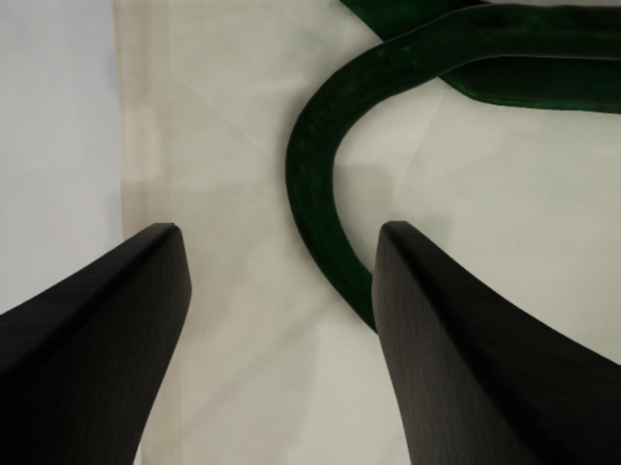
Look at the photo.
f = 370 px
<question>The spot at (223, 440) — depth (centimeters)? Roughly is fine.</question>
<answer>about 14 cm</answer>
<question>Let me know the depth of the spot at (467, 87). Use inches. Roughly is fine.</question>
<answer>about 5 in</answer>
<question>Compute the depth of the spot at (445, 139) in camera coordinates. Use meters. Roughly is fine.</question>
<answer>about 0.14 m</answer>
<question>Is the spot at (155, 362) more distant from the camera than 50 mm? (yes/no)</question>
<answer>yes</answer>
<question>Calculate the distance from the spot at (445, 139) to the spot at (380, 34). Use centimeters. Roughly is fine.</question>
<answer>about 4 cm</answer>
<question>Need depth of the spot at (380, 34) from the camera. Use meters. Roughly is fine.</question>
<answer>about 0.12 m</answer>
